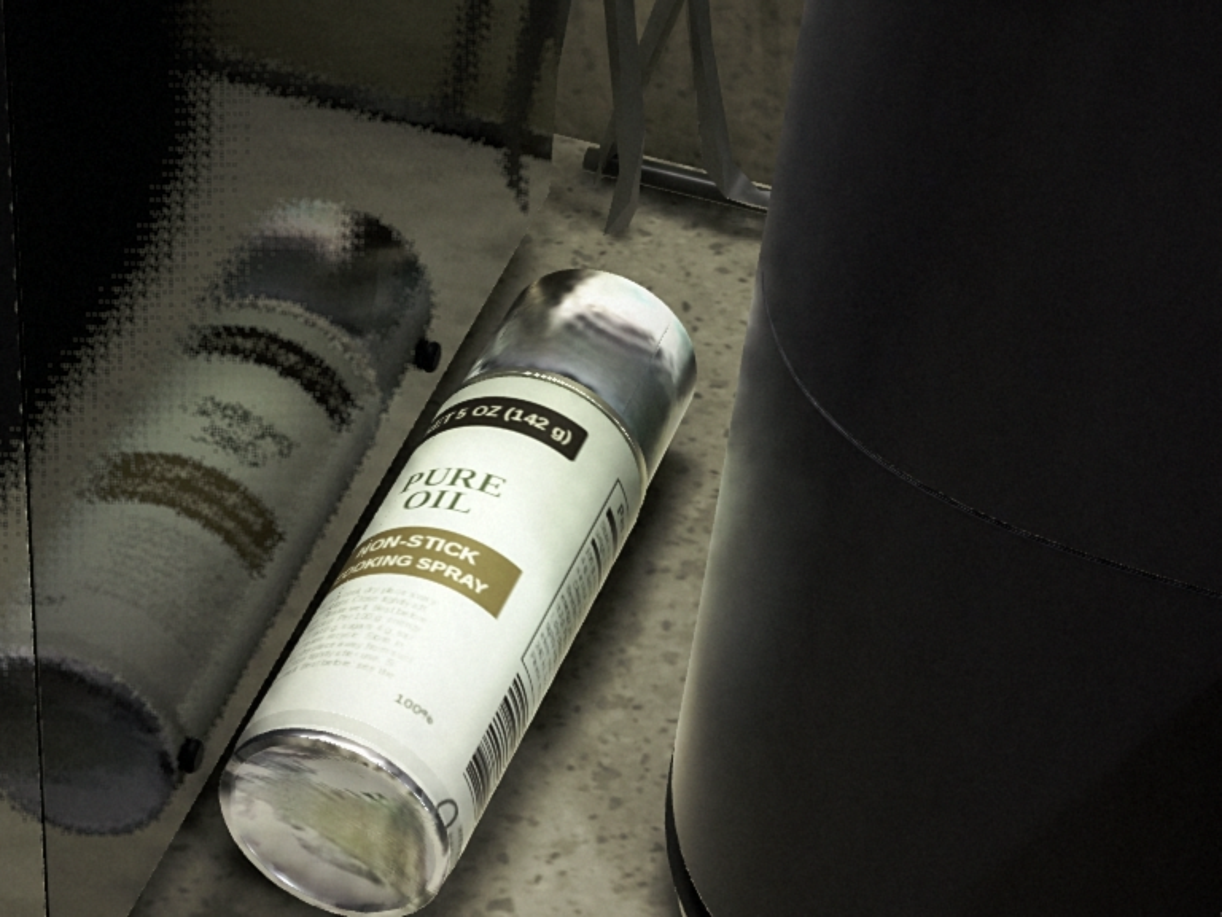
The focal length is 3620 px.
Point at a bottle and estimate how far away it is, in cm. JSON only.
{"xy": [484, 540], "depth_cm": 77.5}
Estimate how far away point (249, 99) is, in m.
0.669
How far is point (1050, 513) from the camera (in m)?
0.619
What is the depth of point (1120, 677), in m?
0.632
